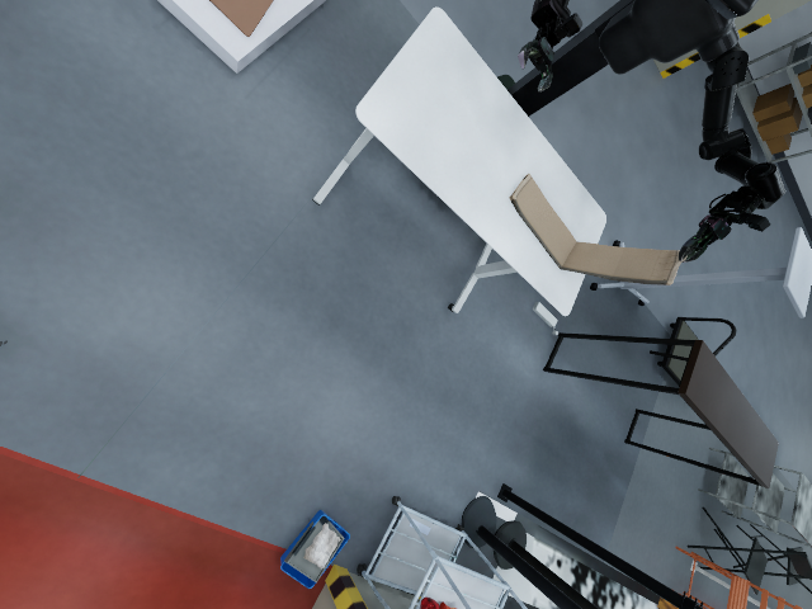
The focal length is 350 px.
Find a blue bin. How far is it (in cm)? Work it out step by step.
Pixel: (320, 532)
Opposite edges: (297, 536), (330, 562)
Span in the image = √((330 - 297)² + (562 - 536)²) = 42 px
Actual span ≈ 21.1 cm
Depth = focal length × actual span / span in the image = 350 × 21.1 / 42 = 175.8 cm
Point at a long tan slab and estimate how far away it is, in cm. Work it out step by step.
Pixel: (645, 269)
Opposite edges: (512, 205), (670, 285)
Span in the image = √((670 - 512)² + (285 - 205)²) = 177 px
Actual span ≈ 64.5 cm
Depth = focal length × actual span / span in the image = 350 × 64.5 / 177 = 127.5 cm
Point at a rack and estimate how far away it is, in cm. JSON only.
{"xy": [420, 562], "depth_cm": 197.8}
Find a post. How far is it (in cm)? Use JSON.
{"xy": [484, 532], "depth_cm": 218.1}
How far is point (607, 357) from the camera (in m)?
2.98
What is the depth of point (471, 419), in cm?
227.5
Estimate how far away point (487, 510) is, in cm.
228.3
